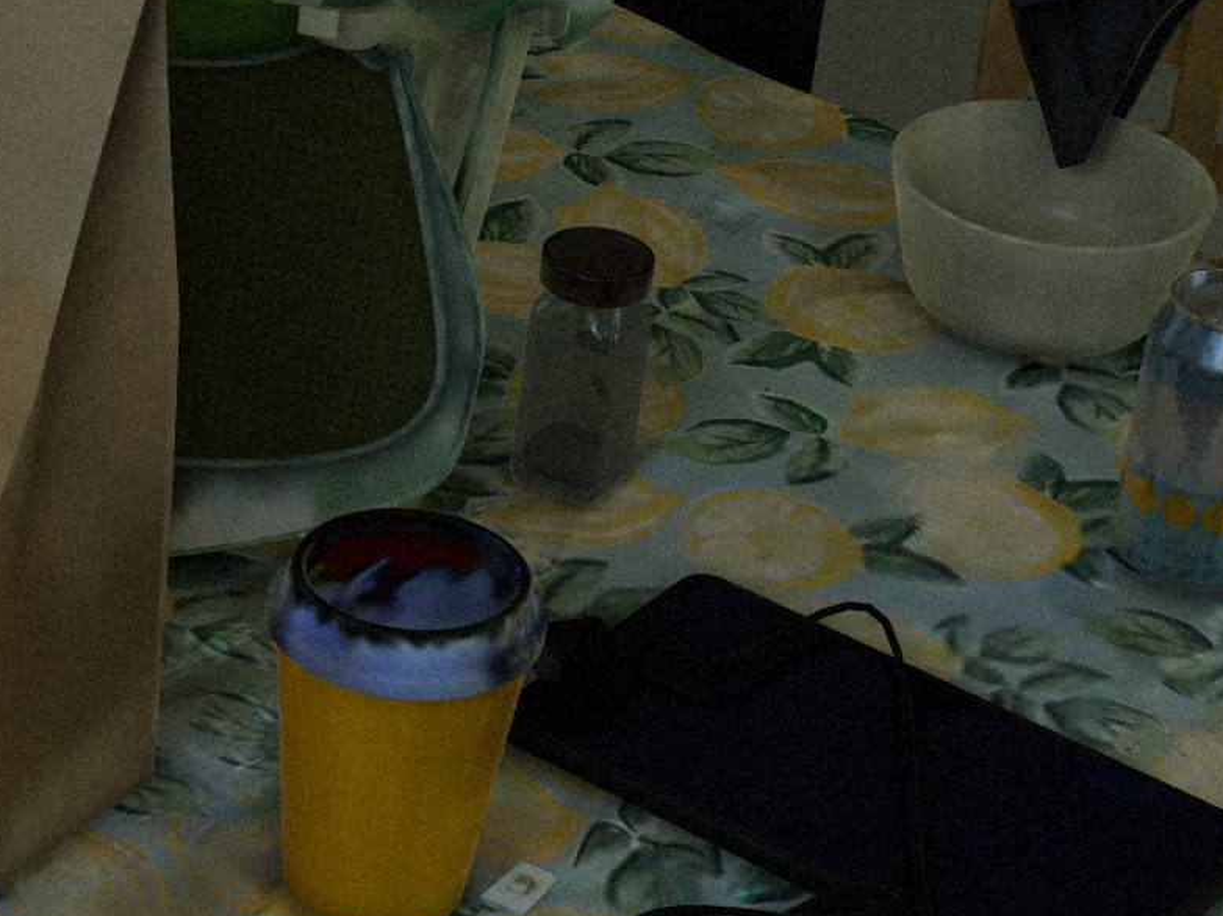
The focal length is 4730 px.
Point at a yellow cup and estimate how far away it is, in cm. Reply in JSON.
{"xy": [380, 729], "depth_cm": 161.1}
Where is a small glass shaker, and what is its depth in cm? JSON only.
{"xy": [587, 391], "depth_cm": 190.4}
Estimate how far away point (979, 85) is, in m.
2.58
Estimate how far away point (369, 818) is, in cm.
163.3
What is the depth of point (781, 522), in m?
1.94
